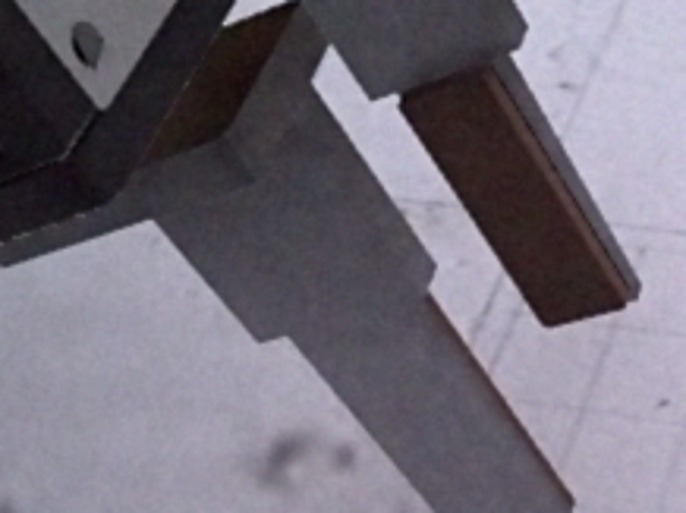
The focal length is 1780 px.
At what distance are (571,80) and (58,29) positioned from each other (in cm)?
26.0

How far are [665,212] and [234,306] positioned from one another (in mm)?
163

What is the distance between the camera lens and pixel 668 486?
307 millimetres

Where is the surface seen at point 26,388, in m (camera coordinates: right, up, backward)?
(-0.061, -0.026, -0.351)

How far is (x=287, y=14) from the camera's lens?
0.641ft

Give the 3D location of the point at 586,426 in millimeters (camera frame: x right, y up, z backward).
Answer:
(44, -31, -321)

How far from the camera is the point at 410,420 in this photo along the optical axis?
0.754ft

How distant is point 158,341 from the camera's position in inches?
14.01

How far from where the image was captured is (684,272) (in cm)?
35.0

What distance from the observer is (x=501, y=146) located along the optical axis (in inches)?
10.17

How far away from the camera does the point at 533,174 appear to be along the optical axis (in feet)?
0.85

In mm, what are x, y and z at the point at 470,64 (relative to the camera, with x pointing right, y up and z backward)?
(18, 27, -254)

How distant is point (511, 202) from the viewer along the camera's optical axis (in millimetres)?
265

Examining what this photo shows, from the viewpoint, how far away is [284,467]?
1.063ft

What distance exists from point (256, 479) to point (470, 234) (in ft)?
0.25

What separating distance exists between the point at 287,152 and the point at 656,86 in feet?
0.70
